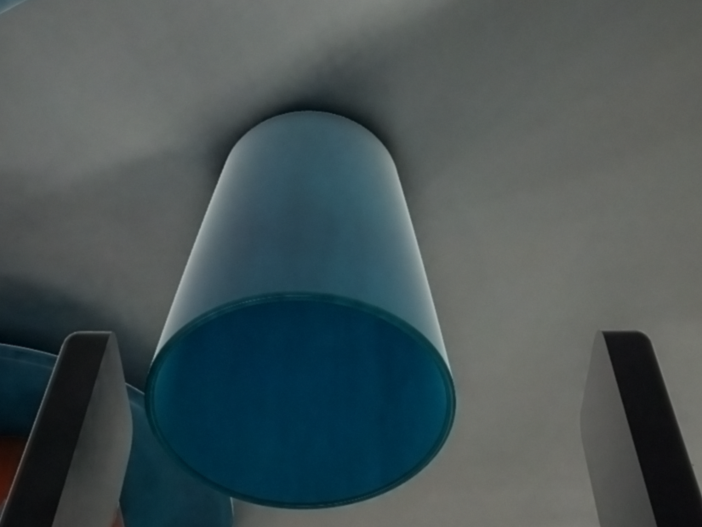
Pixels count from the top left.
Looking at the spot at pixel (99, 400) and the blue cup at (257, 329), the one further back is the blue cup at (257, 329).
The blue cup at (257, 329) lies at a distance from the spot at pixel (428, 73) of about 0.050m.
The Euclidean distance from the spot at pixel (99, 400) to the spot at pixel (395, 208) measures 0.052m.
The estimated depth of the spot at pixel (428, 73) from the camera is 0.167m.
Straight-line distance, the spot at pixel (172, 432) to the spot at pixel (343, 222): 0.037m.
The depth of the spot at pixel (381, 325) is 0.169m.
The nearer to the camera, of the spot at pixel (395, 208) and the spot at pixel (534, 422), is the spot at pixel (395, 208).
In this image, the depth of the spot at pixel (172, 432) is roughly 0.144m.
